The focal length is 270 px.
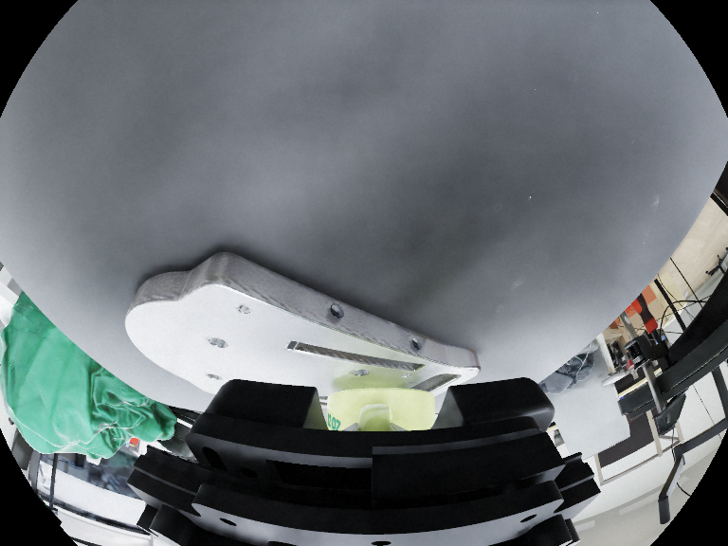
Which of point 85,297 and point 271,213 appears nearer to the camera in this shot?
point 271,213

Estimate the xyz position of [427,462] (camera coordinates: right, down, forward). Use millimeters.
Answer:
(9, 27, 31)

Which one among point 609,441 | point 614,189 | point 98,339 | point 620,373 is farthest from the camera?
point 609,441

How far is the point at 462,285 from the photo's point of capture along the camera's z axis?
15.3 centimetres

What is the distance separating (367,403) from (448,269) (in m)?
0.100

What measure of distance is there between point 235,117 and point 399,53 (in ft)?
0.190

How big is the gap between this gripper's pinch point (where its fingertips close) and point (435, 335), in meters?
0.085

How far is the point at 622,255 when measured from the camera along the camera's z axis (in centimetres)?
14.4

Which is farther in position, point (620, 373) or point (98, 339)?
point (620, 373)

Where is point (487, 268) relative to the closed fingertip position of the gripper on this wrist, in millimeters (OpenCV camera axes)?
(65, -92, 3)

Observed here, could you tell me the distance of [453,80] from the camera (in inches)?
2.81

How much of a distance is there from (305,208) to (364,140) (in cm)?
3.7

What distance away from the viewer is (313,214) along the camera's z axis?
0.362 feet

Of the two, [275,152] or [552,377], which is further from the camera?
[552,377]

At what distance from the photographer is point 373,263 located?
134mm

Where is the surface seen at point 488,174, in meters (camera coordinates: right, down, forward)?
(0.051, -0.040, 0.100)

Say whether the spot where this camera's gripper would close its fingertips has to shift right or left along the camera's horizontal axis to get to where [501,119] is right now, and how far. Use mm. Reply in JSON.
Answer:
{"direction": "right", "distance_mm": 47}

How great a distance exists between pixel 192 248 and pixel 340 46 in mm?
111

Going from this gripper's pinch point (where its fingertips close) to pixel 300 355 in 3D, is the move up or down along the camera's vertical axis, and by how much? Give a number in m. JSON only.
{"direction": "up", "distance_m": 0.039}

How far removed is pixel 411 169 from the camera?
9.7cm

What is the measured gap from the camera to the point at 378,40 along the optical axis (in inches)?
2.43

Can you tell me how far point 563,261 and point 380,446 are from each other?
0.171 meters

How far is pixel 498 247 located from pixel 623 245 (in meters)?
0.121

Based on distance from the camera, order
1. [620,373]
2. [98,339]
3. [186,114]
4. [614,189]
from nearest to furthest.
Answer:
[186,114], [614,189], [98,339], [620,373]

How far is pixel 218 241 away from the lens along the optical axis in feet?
0.379

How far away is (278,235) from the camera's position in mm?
117

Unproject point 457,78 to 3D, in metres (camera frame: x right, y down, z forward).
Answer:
(0.031, -0.065, 0.071)
